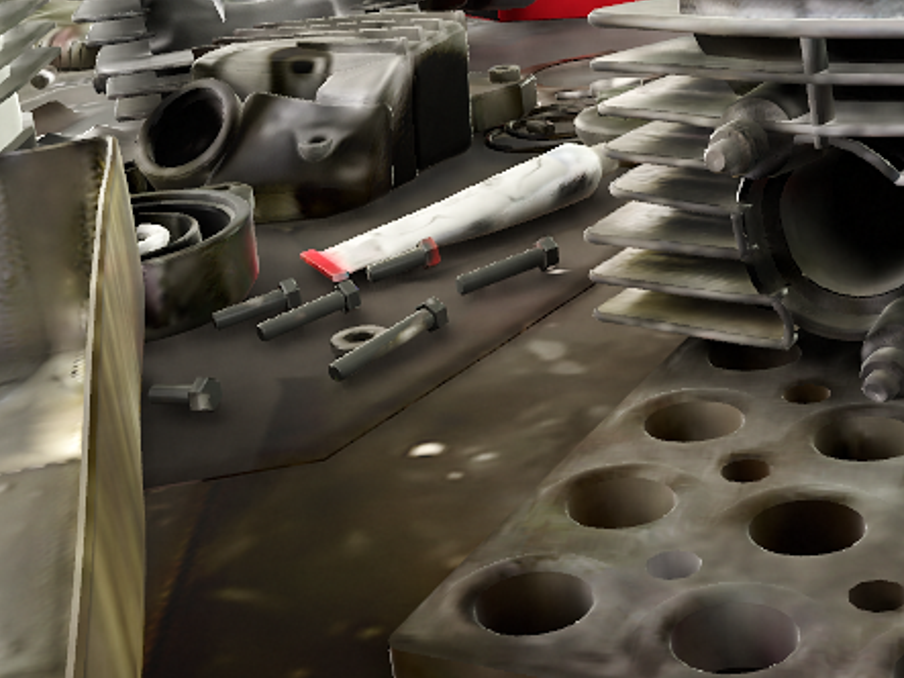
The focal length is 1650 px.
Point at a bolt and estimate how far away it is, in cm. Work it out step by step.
Position in the image: (549, 258)
Endpoints: (459, 293), (558, 248)
Size in the image = √((558 − 459)² + (293 − 248)²) = 109 px
True size ≈ 3.0 cm
Distance = focal length × true size ÷ size in the image = 1650 × 3.0 ÷ 109 = 45.4 cm
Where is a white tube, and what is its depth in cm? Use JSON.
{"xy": [541, 178], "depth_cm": 48.9}
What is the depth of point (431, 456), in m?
0.354
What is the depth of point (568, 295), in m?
0.435
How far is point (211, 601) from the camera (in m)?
0.306
